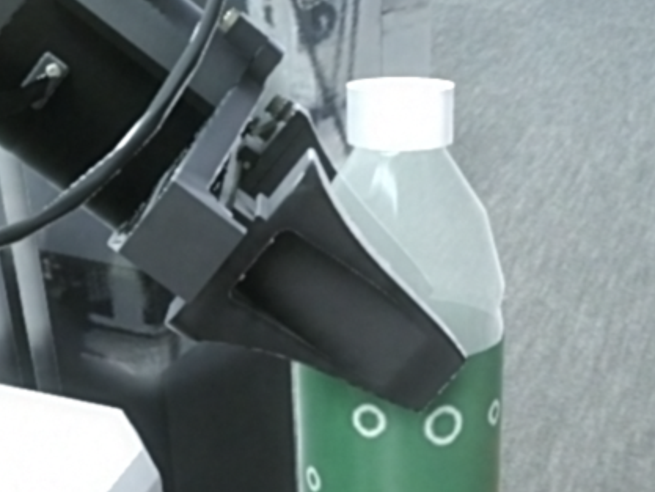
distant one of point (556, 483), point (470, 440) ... point (556, 483)
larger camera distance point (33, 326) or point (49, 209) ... point (33, 326)
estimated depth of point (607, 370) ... 2215 mm
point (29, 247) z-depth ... 1196 mm
